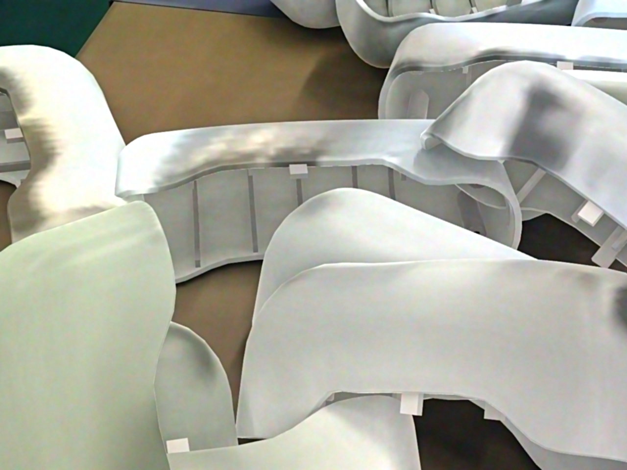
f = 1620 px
Q: what is distance of the spot at pixel x=63, y=222 to the camera
Answer in a sentence.
A: That's 0.359 m.
Q: At what distance from the camera does the spot at pixel x=117, y=207 appear? Answer in a sentence.
A: That's 0.269 m.
Q: What's the distance from my viewpoint to the spot at pixel x=600, y=299? Tell me briefly.
A: Approximately 0.272 m.
